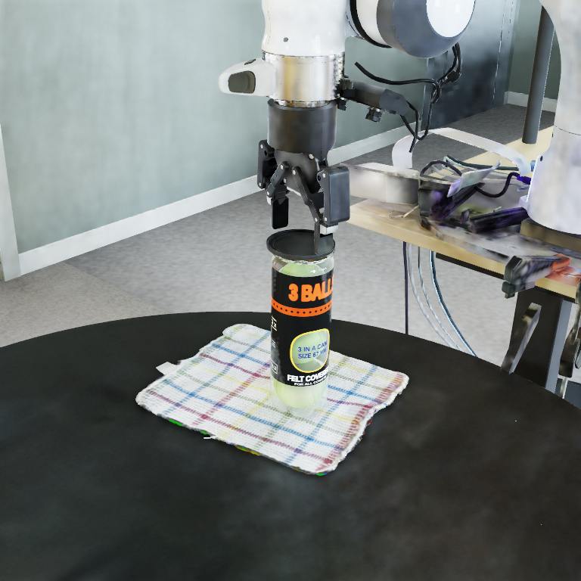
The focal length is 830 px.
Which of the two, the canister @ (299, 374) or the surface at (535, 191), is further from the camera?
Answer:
The surface at (535, 191) is the farther one.
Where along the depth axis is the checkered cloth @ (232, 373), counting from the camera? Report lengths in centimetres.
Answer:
Approximately 113 centimetres.
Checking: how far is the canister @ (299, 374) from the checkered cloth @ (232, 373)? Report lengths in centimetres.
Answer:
Straight line: 16 centimetres.
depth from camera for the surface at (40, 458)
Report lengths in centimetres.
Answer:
It's about 96 centimetres away.
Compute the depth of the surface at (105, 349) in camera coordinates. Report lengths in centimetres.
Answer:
The surface at (105, 349) sits about 119 centimetres away.
